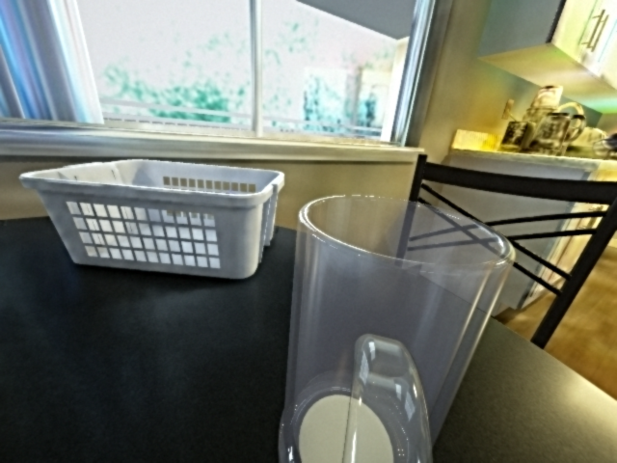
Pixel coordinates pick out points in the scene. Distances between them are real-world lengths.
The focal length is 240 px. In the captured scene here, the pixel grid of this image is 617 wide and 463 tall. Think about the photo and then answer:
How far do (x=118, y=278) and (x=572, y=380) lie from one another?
1.594 ft

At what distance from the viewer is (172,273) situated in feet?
1.035

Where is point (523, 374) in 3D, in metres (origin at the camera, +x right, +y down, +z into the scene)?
(0.192, 0.128, 0.213)

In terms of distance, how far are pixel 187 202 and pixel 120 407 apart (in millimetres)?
177

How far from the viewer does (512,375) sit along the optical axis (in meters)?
0.211

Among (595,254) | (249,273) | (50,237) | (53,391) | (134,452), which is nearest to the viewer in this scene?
(134,452)

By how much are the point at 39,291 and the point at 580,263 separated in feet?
3.240

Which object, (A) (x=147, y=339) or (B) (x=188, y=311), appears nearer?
(A) (x=147, y=339)

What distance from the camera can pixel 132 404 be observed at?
0.167 m

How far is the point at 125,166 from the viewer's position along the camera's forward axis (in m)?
0.407

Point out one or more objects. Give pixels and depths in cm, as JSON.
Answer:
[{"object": "chair", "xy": [556, 313], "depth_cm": 59.7}, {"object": "clear mug", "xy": [351, 325], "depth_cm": 7.3}, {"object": "white container", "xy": [119, 226], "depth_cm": 38.6}]

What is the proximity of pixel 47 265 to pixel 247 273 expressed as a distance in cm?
26.3

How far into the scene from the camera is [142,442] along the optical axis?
14.8 centimetres

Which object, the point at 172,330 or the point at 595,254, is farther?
the point at 595,254

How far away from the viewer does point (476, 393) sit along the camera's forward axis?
194 mm

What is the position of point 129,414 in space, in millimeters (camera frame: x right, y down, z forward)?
(-121, 124, 162)

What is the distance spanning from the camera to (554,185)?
1.976ft

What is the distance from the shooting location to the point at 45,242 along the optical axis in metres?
0.368
